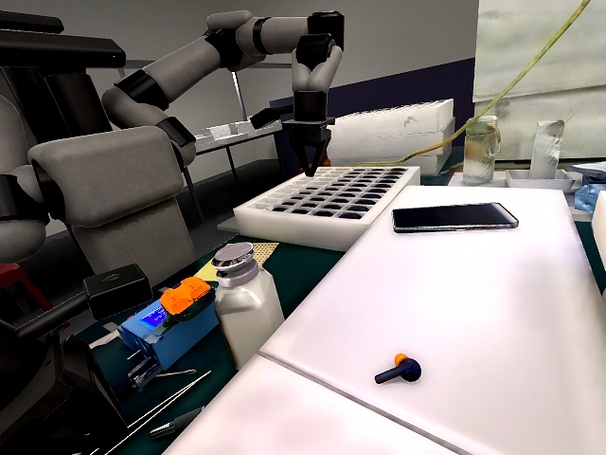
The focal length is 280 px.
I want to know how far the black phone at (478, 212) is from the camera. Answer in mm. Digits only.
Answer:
420
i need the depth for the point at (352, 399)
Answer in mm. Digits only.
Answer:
209
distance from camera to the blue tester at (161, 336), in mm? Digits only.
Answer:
320
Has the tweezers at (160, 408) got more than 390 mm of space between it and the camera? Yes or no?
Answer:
No.
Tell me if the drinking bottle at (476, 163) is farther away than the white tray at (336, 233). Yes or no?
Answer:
Yes.
